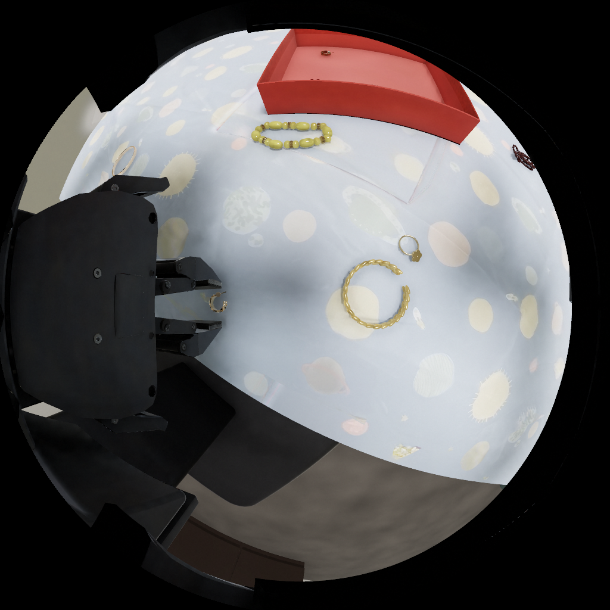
The estimated distance from the spot at (270, 432) to the yellow-green bead bracelet seen at (274, 144) is 0.465m.
A string stretched from the spot at (113, 275) to the spot at (161, 456) would measure 0.271m.
The nearer to the camera, of the gold braided cuff bangle seen at (398, 316) and the spot at (168, 383), is the gold braided cuff bangle seen at (398, 316).
The estimated depth of the yellow-green bead bracelet seen at (274, 144) from the camera is 0.169m.
The spot at (161, 456) has a depth from the camera of 0.178m.
Of the two, the spot at (174, 483) and the spot at (360, 95), the farther is the spot at (174, 483).
From the camera, the spot at (103, 433) is more distant than the spot at (113, 275) by 0.091m.
